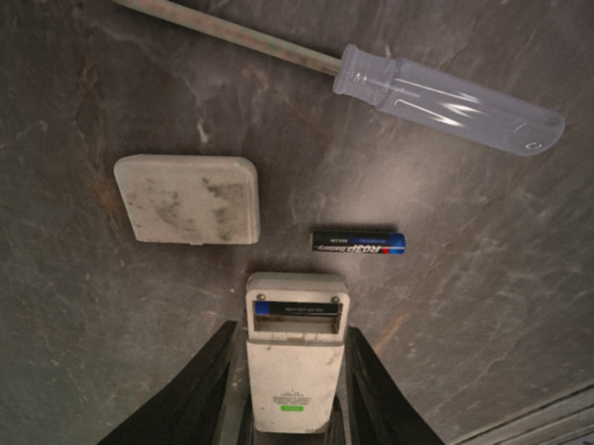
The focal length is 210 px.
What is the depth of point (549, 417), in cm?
18.5
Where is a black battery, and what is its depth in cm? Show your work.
Location: (292, 310)
Endpoints: (254, 307), (338, 310)
Size in pixels = √((338 − 254)² + (310 − 307)²) = 84 px
Actual size ≈ 4.2 cm
Depth = focal length × actual size / size in pixels = 210 × 4.2 / 84 = 10.5 cm
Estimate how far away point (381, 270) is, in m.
0.114
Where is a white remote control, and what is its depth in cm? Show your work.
Location: (306, 377)
Endpoints: (247, 351), (342, 354)
Size in pixels = √((342 − 247)² + (354 − 351)²) = 95 px
Actual size ≈ 5.3 cm
Depth = focal length × actual size / size in pixels = 210 × 5.3 / 95 = 11.7 cm
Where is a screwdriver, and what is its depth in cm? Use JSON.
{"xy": [513, 136], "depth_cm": 7.2}
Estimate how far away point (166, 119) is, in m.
0.083
